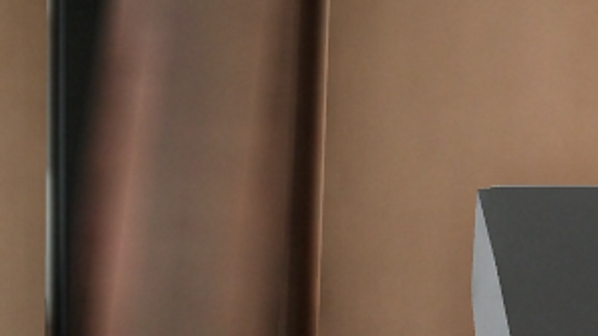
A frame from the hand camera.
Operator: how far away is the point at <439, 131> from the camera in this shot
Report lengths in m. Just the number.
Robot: 0.120
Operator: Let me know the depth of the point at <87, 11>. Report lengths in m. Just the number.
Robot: 0.084
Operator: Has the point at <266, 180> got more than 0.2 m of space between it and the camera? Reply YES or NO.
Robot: NO.
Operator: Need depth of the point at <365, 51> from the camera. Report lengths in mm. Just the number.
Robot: 122
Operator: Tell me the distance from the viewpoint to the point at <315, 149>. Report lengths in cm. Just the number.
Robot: 8.2
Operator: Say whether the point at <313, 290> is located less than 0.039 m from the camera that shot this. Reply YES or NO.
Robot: NO.
